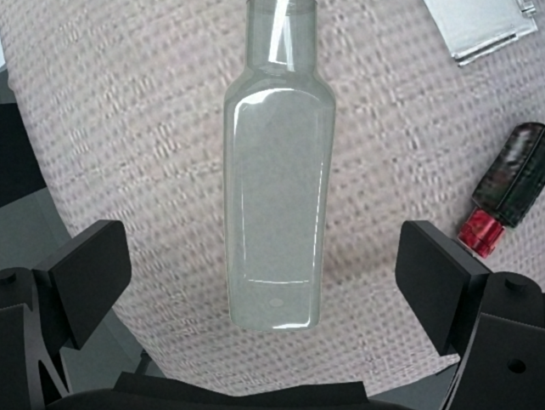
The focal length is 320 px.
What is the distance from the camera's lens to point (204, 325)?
254mm

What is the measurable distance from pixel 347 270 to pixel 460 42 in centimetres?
18.8

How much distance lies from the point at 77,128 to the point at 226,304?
17.9 cm

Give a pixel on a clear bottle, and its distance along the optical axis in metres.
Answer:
[276, 262], 0.166 metres

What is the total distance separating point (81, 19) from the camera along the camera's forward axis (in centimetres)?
18.1

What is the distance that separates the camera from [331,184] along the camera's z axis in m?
0.215

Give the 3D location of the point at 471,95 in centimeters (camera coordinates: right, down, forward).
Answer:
(14.5, -7.8, 19.3)

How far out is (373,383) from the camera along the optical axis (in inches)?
10.79

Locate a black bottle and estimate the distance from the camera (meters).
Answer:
[509, 173], 0.182 meters

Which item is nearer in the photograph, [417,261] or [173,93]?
[417,261]

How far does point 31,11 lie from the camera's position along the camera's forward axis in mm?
176

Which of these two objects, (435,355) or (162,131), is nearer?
(162,131)

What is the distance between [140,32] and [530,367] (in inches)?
9.51

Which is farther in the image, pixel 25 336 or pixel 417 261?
pixel 417 261

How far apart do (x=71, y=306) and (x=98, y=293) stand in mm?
13

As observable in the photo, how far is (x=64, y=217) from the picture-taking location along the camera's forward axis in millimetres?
231

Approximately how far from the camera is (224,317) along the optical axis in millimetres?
250

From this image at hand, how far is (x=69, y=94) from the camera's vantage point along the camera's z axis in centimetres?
19.8

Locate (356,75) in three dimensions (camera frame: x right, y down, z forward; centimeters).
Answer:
(5.4, -8.4, 19.3)
